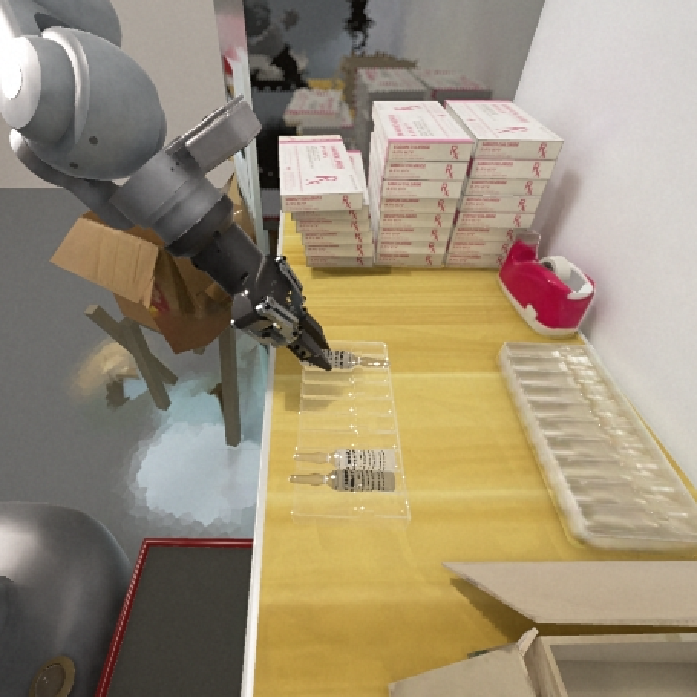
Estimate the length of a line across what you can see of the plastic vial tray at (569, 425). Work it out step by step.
Real size ≈ 20.5 cm
Opposite edges: (561, 343), (645, 552)
Size in pixels = √((645 - 561)² + (552 - 343)²) = 225 px
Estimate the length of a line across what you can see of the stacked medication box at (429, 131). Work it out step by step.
Real size ≈ 12.0 cm
Opposite edges: (377, 131), (465, 131)
Size in pixels = 465 - 377 = 88 px
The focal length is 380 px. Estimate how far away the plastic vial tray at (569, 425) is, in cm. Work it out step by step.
Depth = focal length · real size / size in pixels = 380 · 20.5 / 225 = 34.6 cm
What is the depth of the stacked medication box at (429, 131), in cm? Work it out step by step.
Depth = focal length · real size / size in pixels = 380 · 12.0 / 88 = 51.8 cm
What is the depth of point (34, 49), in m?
0.223
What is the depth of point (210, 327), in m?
0.903
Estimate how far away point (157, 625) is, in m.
0.662
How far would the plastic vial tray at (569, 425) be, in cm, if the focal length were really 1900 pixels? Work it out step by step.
Depth = focal length · real size / size in pixels = 1900 · 20.5 / 225 = 173.1 cm
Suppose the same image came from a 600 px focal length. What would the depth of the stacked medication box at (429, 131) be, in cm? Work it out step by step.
Depth = focal length · real size / size in pixels = 600 · 12.0 / 88 = 81.8 cm
